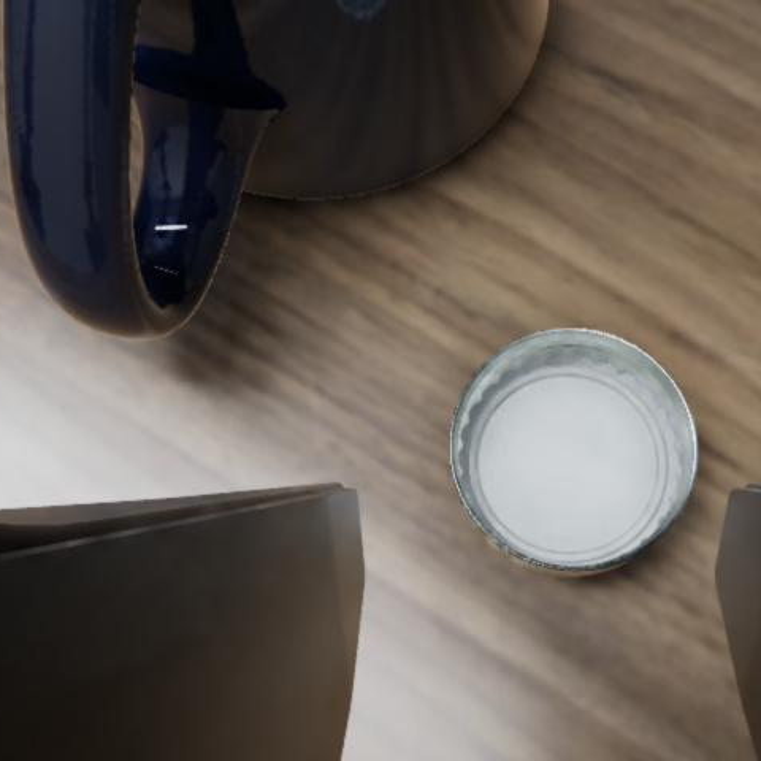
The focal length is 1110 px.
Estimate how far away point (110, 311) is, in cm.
14.6
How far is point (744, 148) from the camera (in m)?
0.199
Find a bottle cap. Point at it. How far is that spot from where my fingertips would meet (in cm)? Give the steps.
Where the fingertips would meet: pixel (542, 527), depth: about 10.0 cm
Bottle cap: pixel (593, 438), depth: about 18.3 cm
Forward = object depth - fingertip depth = 18.3 - 10.0 = 8.3 cm
Right of the fingertips: about 1.3 cm
Down from the fingertips: about -0.4 cm
Distance = sqrt(forward^2 + right^2 + down^2) = sqrt(8.3^2 + 1.3^2 + (-0.4)^2) = 8.4 cm
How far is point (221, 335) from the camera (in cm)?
18.9
